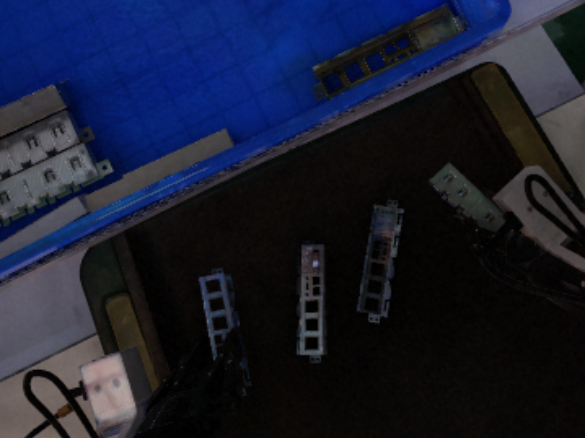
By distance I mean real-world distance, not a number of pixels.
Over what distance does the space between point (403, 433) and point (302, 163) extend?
33.6 centimetres

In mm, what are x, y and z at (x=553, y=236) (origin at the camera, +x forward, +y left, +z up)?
(567, -222, -15)

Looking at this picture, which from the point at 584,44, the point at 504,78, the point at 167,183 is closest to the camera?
the point at 167,183

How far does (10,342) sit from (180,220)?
0.321 m

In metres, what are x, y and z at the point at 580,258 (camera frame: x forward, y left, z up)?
(0.535, -0.232, -0.032)

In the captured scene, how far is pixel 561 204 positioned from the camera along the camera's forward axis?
0.524 m

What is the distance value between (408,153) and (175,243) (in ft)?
0.998

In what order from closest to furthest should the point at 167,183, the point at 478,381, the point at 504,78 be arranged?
the point at 167,183 → the point at 478,381 → the point at 504,78

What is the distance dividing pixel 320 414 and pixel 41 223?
389 millimetres

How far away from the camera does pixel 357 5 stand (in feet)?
1.885

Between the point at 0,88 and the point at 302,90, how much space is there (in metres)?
0.257

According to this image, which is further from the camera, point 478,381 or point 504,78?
point 504,78

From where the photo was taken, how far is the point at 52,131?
1.913 feet

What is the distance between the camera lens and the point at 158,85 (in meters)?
0.581

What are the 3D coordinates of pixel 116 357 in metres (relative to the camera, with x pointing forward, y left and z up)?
(0.571, 0.144, -0.113)

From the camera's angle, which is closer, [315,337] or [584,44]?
[315,337]

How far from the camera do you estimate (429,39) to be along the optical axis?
1.844 feet

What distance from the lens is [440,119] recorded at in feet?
2.707

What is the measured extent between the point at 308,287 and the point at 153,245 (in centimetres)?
20.1

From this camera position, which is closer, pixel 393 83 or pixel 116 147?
pixel 393 83

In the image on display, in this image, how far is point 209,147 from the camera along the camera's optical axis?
54.7 centimetres

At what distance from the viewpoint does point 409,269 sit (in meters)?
0.794

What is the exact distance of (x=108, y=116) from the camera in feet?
1.909
